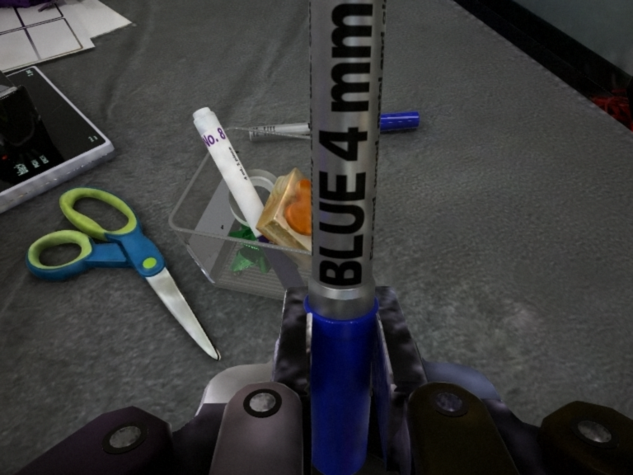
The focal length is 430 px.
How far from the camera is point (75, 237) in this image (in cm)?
33.6

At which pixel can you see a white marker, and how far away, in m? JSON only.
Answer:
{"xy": [216, 143], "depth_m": 0.284}

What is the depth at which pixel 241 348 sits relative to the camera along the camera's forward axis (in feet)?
0.943

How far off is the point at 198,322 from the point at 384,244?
0.497 feet

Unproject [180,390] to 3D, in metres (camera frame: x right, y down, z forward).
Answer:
(-0.086, 0.096, 0.271)

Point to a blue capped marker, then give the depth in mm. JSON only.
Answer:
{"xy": [340, 59], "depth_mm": 72}

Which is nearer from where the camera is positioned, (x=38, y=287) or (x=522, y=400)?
(x=522, y=400)

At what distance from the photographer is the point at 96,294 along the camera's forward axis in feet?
1.037

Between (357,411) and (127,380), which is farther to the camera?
(127,380)

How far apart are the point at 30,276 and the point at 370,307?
0.320m

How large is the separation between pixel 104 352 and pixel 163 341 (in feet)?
0.128

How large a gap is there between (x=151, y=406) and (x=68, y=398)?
0.053m

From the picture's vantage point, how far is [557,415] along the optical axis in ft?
0.204

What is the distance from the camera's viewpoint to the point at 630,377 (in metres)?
0.271

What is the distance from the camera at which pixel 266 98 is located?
0.470 meters

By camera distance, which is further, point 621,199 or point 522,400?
point 621,199

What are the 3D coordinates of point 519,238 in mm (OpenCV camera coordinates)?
(161, 1, 342)

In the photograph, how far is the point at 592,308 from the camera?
30.2 centimetres

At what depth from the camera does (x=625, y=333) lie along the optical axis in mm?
289
